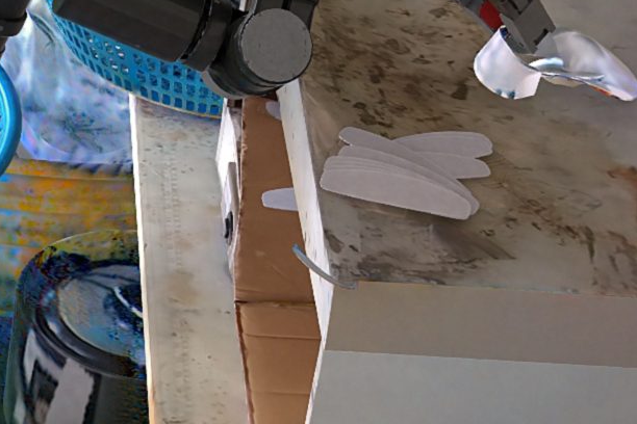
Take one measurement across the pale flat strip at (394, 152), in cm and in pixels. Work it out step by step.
True span ≈ 12.0 cm
Edge pixels: (341, 130), (453, 176)
Span in the image = √((453 - 341)² + (176 - 130)²) = 121 px
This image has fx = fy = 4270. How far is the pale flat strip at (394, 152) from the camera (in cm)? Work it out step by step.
Distance = focal length · true span / span in the image = 4270 · 12.0 / 121 = 423.5 cm
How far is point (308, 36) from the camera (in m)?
4.018
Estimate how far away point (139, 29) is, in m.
4.009
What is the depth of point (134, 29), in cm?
400.9
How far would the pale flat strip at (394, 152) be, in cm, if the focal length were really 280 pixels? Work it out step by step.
Distance = focal length · true span / span in the image = 280 · 12.0 / 121 = 27.8 cm
